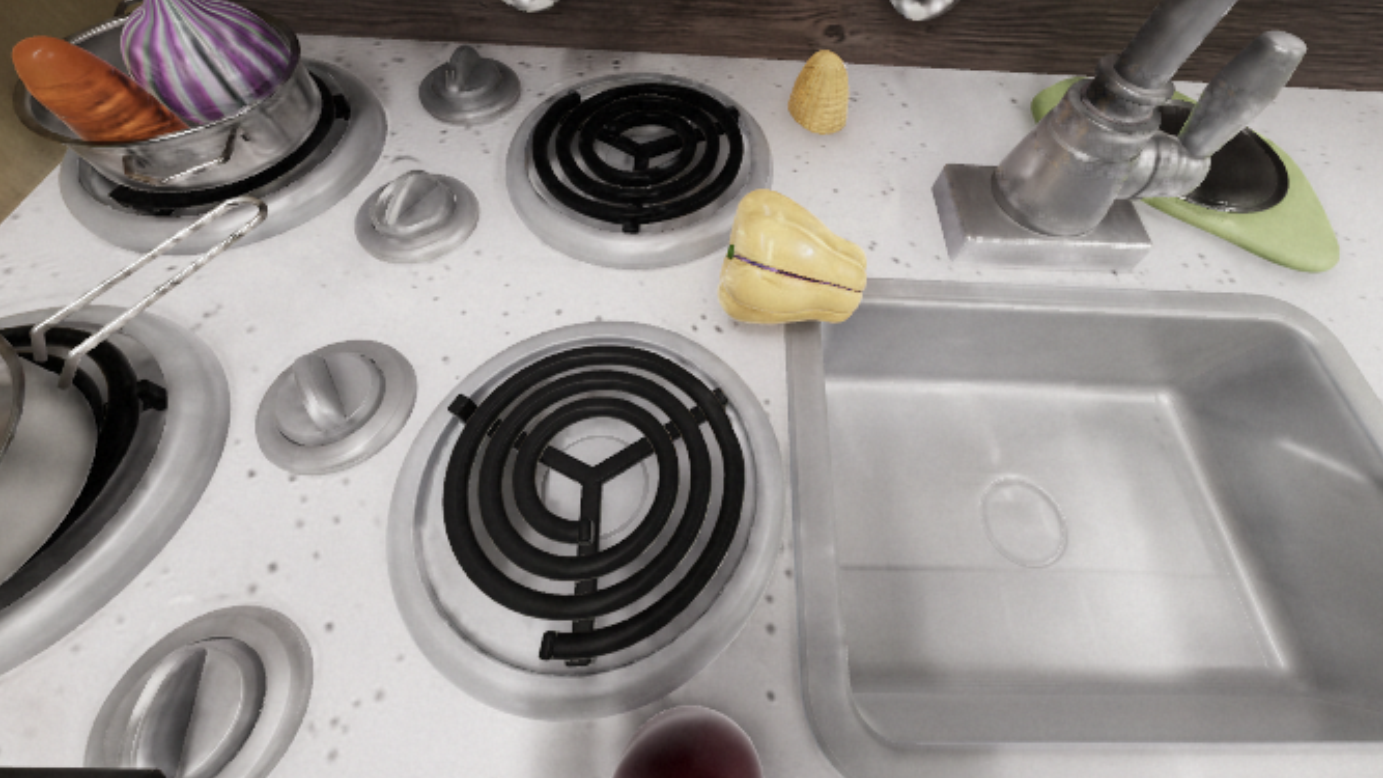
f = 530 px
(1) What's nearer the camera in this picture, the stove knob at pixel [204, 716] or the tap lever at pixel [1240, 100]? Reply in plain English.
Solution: Between the stove knob at pixel [204, 716] and the tap lever at pixel [1240, 100], the one closer to the camera is the stove knob.
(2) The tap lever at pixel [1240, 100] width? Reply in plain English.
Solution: The tap lever at pixel [1240, 100] has a width of 23 millimeters.
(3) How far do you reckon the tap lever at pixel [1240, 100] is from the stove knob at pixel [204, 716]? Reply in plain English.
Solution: The vector from the tap lever at pixel [1240, 100] to the stove knob at pixel [204, 716] has a length of 390 millimeters.
